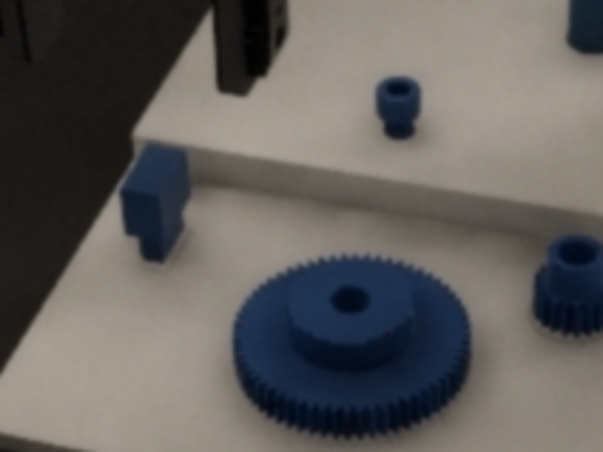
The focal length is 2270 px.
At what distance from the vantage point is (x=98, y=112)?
27.75 inches

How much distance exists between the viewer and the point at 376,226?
2.121 feet

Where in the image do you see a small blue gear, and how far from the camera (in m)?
(587, 291), 0.601 m

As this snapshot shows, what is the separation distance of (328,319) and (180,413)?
4.6 centimetres

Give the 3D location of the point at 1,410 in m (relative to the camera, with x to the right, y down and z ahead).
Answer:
(-0.079, 0.049, 0.594)

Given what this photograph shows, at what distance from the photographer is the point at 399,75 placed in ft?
2.228

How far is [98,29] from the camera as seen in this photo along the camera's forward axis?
2.428 ft

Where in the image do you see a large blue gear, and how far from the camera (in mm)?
(365, 314), 587 mm

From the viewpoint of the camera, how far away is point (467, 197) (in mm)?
636

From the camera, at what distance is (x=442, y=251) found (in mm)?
637

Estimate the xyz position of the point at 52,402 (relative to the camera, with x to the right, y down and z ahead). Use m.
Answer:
(-0.065, 0.046, 0.596)

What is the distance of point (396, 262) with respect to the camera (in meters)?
0.618

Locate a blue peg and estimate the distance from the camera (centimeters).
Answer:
(598, 7), 67.2 centimeters

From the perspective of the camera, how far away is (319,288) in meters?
0.595
